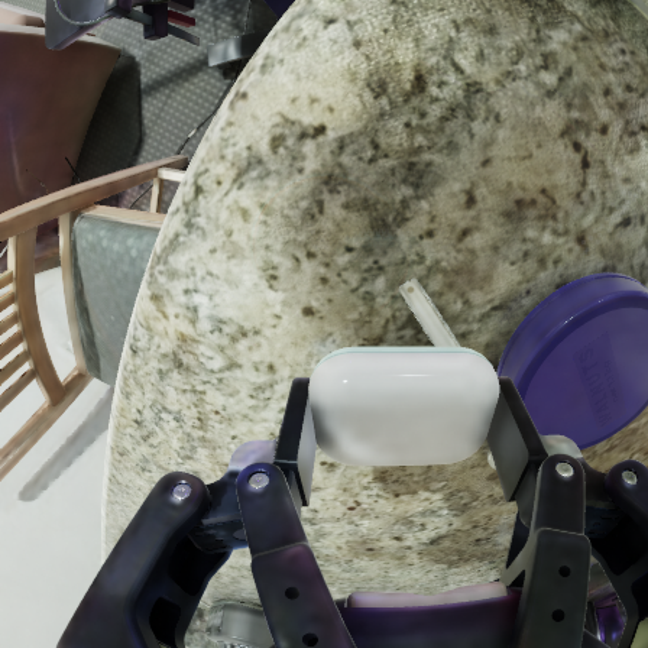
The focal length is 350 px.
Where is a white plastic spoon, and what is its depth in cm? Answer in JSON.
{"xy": [410, 294], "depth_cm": 15.6}
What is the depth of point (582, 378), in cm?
15.8
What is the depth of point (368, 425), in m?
0.10
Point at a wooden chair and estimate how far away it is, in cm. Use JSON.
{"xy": [101, 304], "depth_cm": 51.6}
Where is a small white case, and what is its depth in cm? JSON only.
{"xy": [408, 428], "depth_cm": 10.2}
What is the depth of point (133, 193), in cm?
100.3
